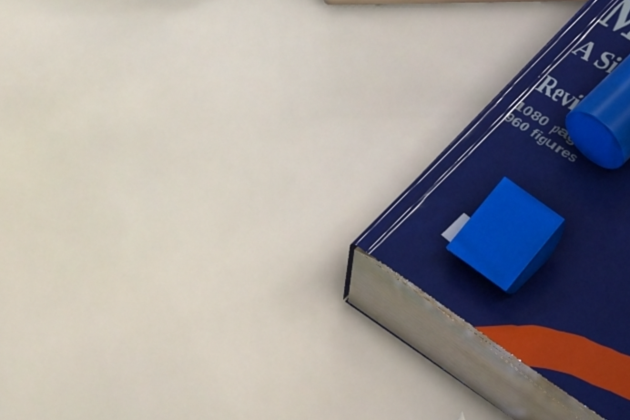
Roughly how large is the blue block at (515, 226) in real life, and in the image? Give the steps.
Real size ≈ 3.7 cm
Opposite edges: (481, 274), (536, 199)
Size in pixels = √((536 − 481)² + (274 − 199)²) = 93 px
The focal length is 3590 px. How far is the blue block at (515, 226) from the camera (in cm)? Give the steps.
Distance from the camera = focal length × real size / size in pixels = 3590 × 3.7 / 93 = 142.8 cm
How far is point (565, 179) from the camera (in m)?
1.429
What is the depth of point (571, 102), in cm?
145.1
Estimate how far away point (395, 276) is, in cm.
140.9
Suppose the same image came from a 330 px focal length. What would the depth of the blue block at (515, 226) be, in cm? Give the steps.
Distance from the camera = focal length × real size / size in pixels = 330 × 3.7 / 93 = 13.1 cm
